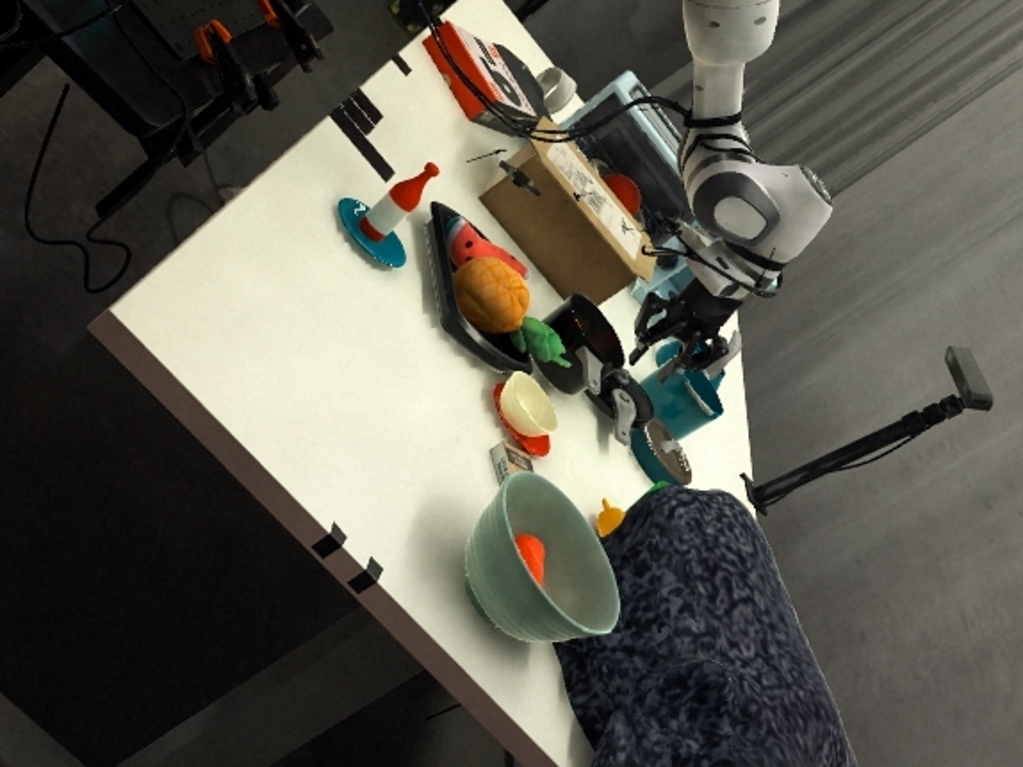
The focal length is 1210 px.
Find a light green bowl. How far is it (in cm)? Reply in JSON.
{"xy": [503, 589], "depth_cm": 103.6}
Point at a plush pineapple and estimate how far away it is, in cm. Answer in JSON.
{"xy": [483, 305], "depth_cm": 140.8}
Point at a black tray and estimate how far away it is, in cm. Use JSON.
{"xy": [492, 357], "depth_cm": 140.6}
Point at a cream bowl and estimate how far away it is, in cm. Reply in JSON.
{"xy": [523, 402], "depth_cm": 140.7}
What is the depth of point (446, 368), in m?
1.325
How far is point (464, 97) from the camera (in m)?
1.909
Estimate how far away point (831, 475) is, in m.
2.392
